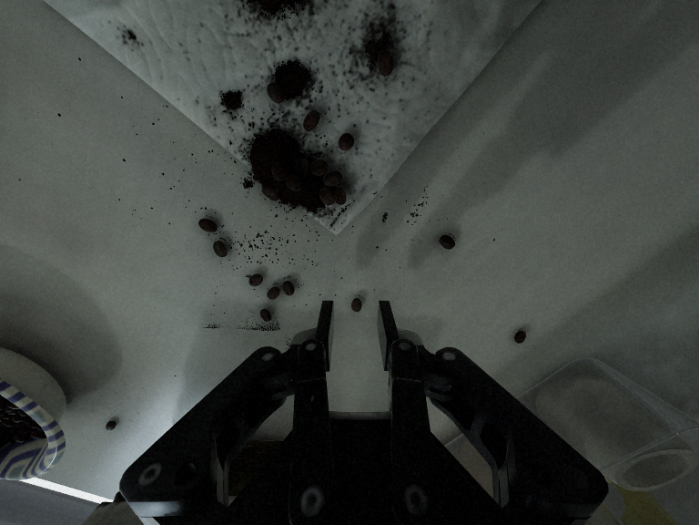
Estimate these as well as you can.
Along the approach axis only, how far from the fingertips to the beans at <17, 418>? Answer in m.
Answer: 0.007 m in the pointing direction.
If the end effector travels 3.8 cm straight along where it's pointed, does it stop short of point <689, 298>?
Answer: no
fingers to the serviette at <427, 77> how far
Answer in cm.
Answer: About 13.6 cm straight-line.
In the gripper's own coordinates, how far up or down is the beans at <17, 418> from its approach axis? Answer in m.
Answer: Go 0.116 m down.
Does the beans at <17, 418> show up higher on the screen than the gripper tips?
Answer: No.
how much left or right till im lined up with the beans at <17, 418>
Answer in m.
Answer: I'd say 0.293 m to the left.
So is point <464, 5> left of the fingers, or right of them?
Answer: Right for point <464, 5>.
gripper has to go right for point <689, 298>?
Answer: yes
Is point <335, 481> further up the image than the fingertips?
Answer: No.
